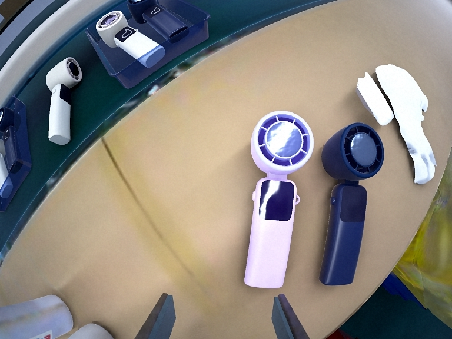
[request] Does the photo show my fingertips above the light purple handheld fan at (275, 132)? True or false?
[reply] false
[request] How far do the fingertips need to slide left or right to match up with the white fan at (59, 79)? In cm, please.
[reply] 28 centimetres to the left
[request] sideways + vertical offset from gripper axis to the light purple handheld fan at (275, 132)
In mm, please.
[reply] 43 millimetres to the right, then 120 millimetres up
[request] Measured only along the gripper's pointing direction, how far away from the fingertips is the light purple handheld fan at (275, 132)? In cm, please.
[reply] 6 centimetres
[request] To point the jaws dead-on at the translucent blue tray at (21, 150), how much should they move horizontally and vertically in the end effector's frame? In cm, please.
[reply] 36 centimetres to the left, then 12 centimetres up
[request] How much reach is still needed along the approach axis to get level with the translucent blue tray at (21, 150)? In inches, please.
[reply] 5 inches
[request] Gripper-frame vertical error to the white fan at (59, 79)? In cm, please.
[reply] 24 centimetres up
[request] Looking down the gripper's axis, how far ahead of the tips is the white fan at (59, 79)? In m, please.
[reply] 0.13 metres
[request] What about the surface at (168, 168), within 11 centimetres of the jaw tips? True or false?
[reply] false
